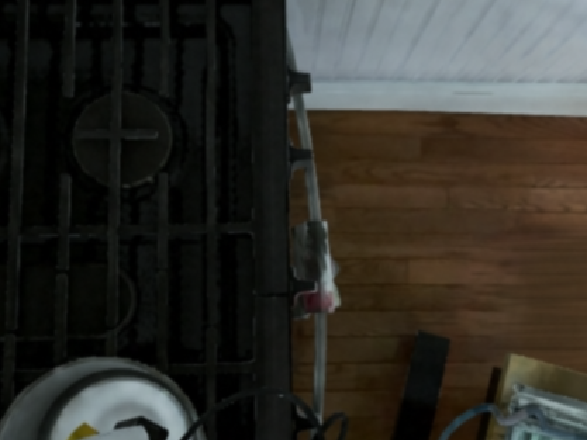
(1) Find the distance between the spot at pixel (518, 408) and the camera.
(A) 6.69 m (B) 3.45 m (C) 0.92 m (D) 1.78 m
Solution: (C)
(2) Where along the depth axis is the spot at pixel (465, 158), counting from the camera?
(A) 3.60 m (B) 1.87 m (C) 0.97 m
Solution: (B)
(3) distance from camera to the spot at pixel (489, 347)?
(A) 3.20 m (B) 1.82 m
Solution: (B)
